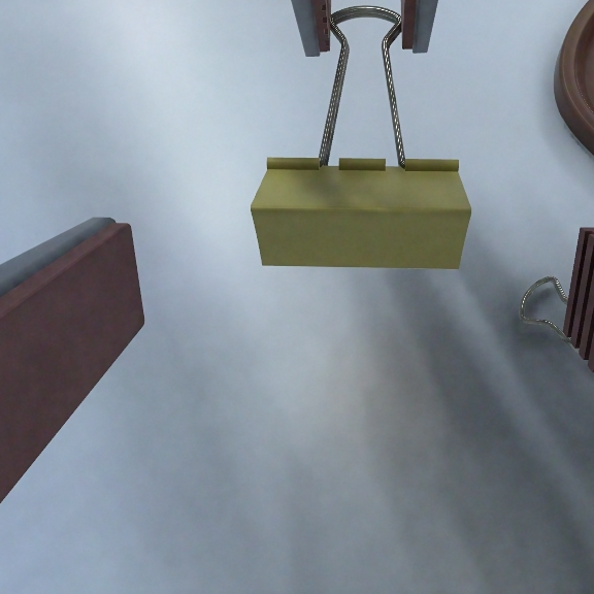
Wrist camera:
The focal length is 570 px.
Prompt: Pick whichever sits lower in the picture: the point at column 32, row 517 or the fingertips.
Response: The point at column 32, row 517 is lower in the picture.

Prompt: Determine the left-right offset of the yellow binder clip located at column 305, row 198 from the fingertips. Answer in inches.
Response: Close to 0.4 in left.

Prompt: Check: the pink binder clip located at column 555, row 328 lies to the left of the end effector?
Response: Nope

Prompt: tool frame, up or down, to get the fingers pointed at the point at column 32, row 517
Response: Go down.

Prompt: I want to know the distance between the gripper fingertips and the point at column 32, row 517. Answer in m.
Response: Close to 0.167 m.

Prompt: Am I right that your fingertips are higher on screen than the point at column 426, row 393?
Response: Yep.

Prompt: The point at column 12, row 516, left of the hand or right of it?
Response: Left for the point at column 12, row 516.

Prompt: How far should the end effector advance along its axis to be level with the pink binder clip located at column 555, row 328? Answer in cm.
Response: About 8.6 cm along the axis.

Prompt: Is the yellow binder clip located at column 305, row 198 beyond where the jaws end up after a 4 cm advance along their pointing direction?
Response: Nope

